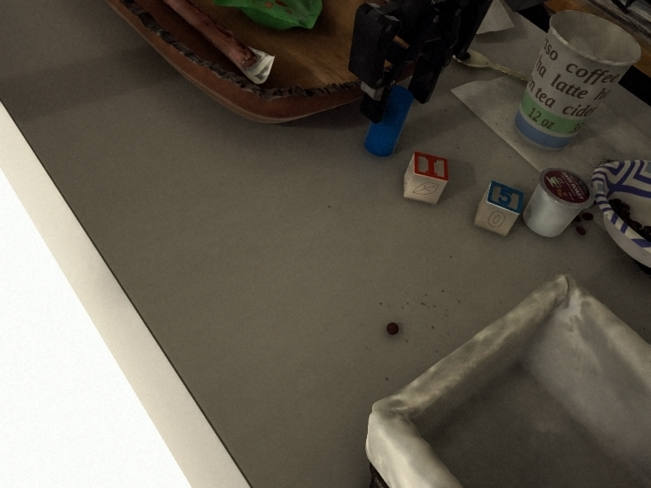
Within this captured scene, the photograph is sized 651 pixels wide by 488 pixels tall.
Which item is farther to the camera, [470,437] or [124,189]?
[124,189]

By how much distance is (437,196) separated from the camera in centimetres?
54.7

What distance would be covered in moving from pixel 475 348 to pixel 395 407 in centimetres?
6.5

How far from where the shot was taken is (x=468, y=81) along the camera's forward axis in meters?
0.704

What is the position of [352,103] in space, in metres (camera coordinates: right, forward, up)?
(0.027, 0.628, 0.139)

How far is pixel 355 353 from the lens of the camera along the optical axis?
0.434 m

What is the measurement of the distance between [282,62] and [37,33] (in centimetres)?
23.1

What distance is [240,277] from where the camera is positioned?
1.495ft

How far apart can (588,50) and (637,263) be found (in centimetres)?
22.1

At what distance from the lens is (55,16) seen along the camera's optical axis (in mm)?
619

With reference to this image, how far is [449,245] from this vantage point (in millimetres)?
524

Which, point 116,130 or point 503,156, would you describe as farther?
point 503,156

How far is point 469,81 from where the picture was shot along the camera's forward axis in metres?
0.705

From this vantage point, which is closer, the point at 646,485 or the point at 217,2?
the point at 646,485

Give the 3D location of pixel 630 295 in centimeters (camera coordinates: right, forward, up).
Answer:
(25.6, 53.1, -4.3)

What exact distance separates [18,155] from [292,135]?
23.6 cm

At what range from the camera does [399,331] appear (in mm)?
454
